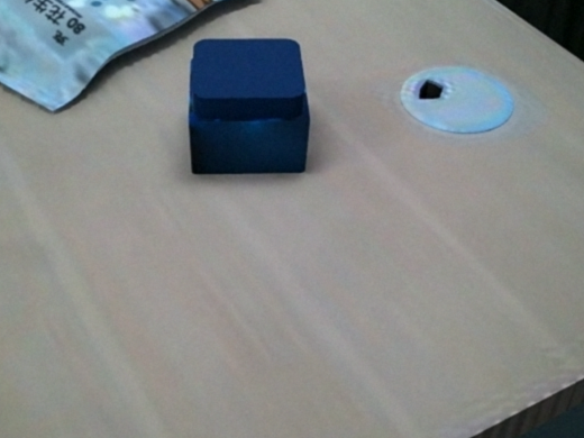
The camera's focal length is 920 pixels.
<question>What distance is the spot at pixel <188, 382> from the camera at? No need to be exact.</question>
<answer>41 cm</answer>
<question>What distance is the dark blue cuboid at <237, 125> from the camera at? No need to be exact.</question>
<answer>49 cm</answer>
<question>Tell me how far into the scene the spot at pixel <218, 386> sits, measured from the camera. No need to be exact.</question>
<answer>41 cm</answer>
